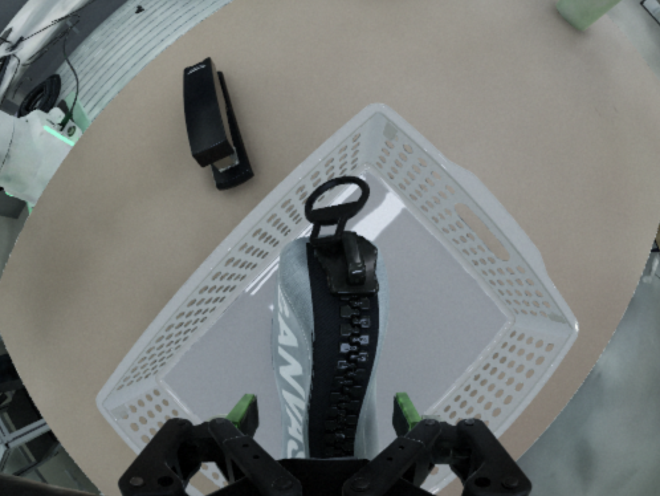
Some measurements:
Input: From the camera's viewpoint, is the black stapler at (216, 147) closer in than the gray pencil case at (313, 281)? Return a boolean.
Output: False
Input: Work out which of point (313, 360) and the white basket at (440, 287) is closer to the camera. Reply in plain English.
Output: Of point (313, 360) and the white basket at (440, 287), the lower depth value goes to point (313, 360).
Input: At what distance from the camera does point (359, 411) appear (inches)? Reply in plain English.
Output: The distance between the lens and point (359, 411) is 5.0 in.
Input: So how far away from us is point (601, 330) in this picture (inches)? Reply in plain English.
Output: The range from the camera to point (601, 330) is 8.6 in.
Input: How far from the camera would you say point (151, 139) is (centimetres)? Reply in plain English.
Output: In this image, the depth of point (151, 139) is roughly 23.7 cm.
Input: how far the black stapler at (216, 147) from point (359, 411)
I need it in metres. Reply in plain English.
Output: The 3D distance between the black stapler at (216, 147) and point (359, 411) comes to 0.181 m.
